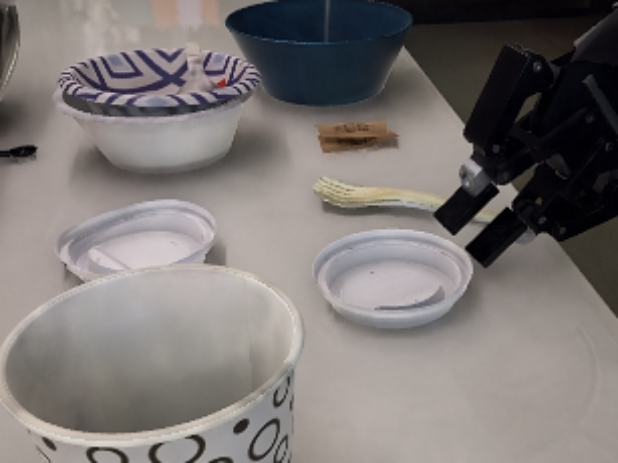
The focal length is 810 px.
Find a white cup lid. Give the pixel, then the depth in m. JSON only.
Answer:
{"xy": [431, 276], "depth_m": 0.486}

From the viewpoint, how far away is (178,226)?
55.4 cm

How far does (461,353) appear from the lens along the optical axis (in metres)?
0.419

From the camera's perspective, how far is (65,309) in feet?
0.892

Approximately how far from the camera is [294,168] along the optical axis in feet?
2.118

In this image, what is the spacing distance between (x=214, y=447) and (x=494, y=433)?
0.183m

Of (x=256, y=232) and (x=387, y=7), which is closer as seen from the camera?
(x=256, y=232)

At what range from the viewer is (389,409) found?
0.383m

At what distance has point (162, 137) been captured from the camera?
0.610 m

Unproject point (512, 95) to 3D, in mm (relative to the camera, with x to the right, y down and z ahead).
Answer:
(109, -72, 429)

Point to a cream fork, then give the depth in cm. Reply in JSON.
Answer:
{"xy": [351, 192], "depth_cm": 58.5}

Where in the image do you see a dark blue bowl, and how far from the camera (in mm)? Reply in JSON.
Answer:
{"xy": [298, 53], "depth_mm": 716}

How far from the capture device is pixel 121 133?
609 mm

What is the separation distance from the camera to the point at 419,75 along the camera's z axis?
33.21 inches

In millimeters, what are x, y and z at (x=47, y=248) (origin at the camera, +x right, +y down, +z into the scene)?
(-166, 13, 547)

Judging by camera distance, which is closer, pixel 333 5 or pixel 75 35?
pixel 333 5

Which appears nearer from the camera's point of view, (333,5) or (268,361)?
(268,361)

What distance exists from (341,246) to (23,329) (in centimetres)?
26.6

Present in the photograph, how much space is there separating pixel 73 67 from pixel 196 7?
50.4 centimetres

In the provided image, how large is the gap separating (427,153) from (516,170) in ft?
0.695

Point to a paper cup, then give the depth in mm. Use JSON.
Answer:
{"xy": [139, 453], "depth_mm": 214}
